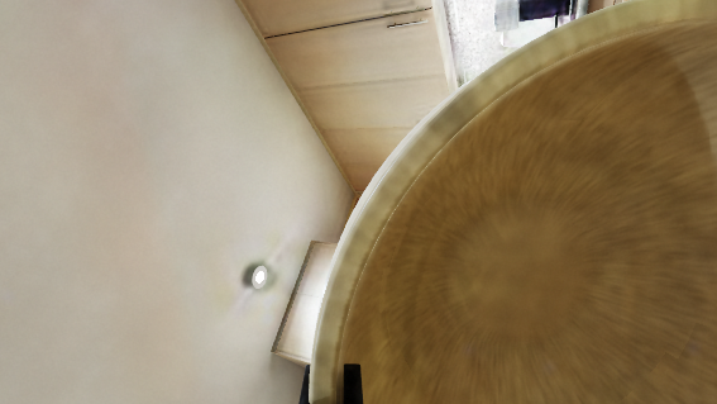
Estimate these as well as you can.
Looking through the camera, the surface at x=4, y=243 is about 119.5 cm away.
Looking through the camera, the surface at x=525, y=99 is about 18.4 cm away.
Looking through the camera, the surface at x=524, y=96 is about 18.1 cm away.
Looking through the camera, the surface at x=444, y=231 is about 24.3 cm away.
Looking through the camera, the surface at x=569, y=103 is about 19.7 cm away.
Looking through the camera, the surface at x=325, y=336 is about 12.8 cm away.
